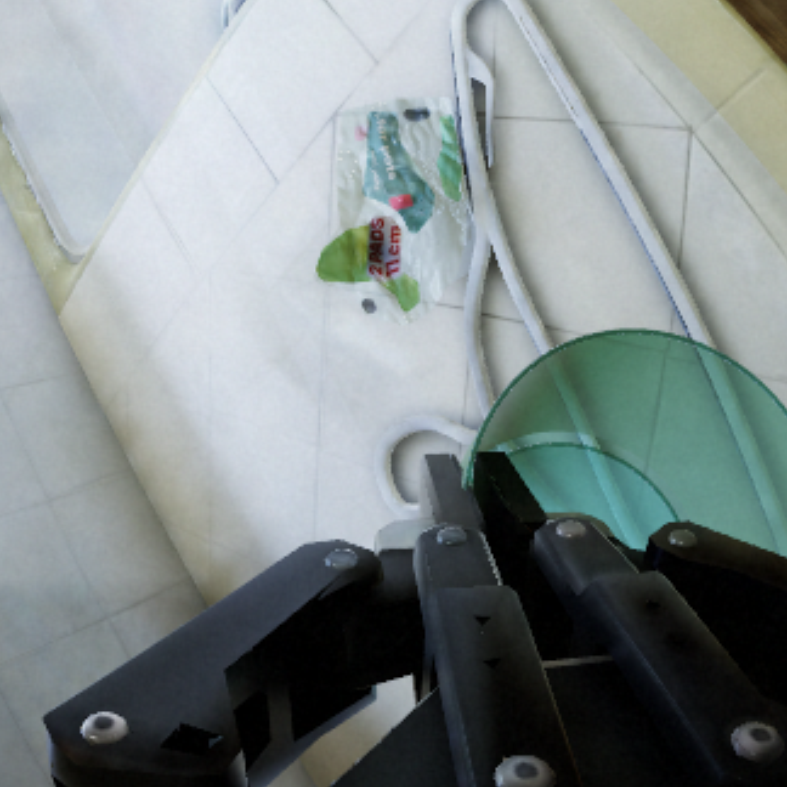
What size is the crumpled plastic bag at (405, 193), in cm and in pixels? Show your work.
Physical span: about 12.6 cm
Endpoints: (383, 320), (422, 97)
Apparent span = sqrt((422 - 383)^2 + (320 - 97)^2) = 226 px
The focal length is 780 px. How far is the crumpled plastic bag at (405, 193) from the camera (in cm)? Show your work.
Distance from the camera = focal length * physical span / apparent span = 780 * 12.6 / 226 = 43.5 cm
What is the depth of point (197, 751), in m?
0.080
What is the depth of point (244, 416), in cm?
55.5
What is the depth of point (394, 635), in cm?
11.5
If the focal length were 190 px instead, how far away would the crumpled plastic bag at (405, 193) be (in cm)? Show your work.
Distance from the camera = focal length * physical span / apparent span = 190 * 12.6 / 226 = 10.6 cm
